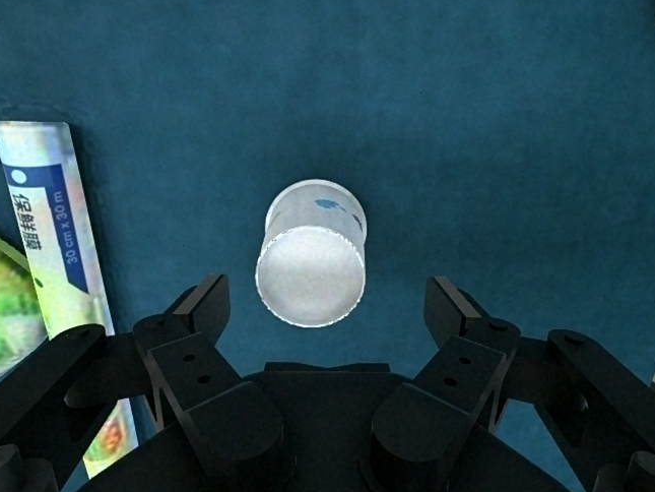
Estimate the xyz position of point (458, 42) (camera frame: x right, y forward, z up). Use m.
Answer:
(0.082, 0.201, 0.128)

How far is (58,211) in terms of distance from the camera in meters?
0.205

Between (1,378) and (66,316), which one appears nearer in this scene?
(66,316)

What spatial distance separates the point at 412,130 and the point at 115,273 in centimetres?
24.3

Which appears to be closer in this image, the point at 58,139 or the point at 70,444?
the point at 70,444

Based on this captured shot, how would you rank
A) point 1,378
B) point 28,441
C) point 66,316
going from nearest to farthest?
point 28,441, point 66,316, point 1,378

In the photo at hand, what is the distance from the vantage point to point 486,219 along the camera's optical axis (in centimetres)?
23.9

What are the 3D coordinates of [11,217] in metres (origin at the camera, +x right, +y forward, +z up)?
(-0.228, 0.238, 0.022)

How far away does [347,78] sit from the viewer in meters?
0.208

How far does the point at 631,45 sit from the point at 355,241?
8.64 inches

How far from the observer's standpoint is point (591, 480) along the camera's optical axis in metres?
0.075

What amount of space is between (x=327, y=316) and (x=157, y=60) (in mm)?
190

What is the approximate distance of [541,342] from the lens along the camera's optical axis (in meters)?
0.100

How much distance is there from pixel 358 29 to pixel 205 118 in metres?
0.113

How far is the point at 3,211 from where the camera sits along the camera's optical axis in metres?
0.237

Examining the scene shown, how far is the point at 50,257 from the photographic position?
0.689ft

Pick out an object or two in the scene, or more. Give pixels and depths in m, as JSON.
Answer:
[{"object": "white paper cup", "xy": [309, 294], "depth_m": 0.168}]

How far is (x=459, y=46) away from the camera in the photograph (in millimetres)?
202
